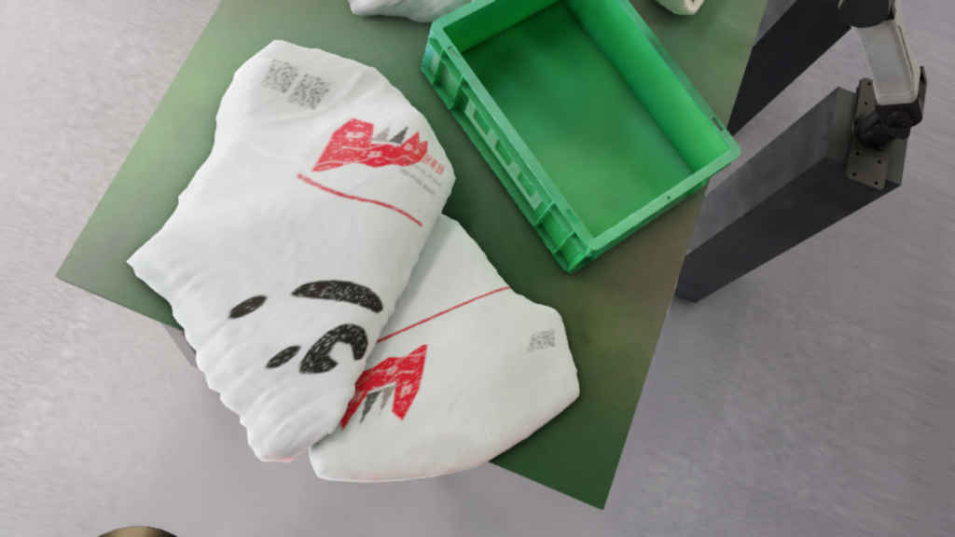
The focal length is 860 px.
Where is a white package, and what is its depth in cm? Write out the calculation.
Location: (343, 193)
Endpoints: (208, 385), (385, 78)
Size in pixels = sqrt((385 - 208)^2 + (385 - 78)^2) = 354 px
True size: about 49.1 cm
Depth = focal length * true size / size in pixels = 860 * 49.1 / 354 = 119.3 cm
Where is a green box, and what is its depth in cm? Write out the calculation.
Location: (530, 111)
Endpoints: (487, 162), (658, 40)
Size in pixels = sqrt((658 - 487)^2 + (162 - 40)^2) = 210 px
True size: about 31.1 cm
Depth = focal length * true size / size in pixels = 860 * 31.1 / 210 = 127.4 cm
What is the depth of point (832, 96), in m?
1.475
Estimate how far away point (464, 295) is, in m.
1.187
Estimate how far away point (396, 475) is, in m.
1.126
